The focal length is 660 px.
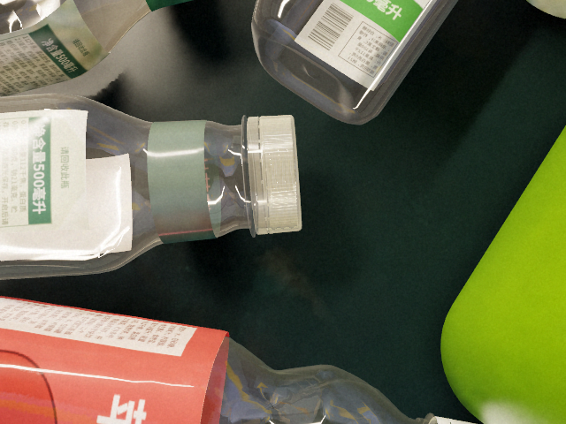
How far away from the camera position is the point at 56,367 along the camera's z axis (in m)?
0.19

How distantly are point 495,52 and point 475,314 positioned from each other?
0.12m

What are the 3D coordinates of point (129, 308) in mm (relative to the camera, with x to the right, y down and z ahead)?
(-59, 37, 251)

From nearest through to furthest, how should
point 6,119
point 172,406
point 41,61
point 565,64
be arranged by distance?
1. point 172,406
2. point 6,119
3. point 41,61
4. point 565,64

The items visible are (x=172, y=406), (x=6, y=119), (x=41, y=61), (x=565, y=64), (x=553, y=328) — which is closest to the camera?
(x=553, y=328)

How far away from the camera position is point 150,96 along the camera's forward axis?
0.870ft

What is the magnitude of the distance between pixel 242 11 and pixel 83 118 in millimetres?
96

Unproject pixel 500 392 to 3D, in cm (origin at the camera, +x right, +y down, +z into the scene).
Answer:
(5.1, 4.3, 15.4)

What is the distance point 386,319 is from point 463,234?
0.146 ft

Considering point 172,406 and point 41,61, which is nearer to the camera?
point 172,406

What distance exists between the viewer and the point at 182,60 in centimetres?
26.7

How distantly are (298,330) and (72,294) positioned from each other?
0.09m

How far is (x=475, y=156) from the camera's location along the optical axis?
25.7cm

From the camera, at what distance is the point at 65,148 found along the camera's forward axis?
0.661 ft

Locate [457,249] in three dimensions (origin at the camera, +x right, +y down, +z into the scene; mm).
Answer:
(67, 14, 251)

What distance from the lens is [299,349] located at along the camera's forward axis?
0.25 meters

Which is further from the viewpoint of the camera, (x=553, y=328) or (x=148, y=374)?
(x=148, y=374)

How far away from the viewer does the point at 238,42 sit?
0.27m

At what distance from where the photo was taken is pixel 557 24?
0.27 meters

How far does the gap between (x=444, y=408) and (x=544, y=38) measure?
0.498ft

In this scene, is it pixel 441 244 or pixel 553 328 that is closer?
pixel 553 328

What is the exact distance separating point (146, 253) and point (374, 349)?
9.4cm

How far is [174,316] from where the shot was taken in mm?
250
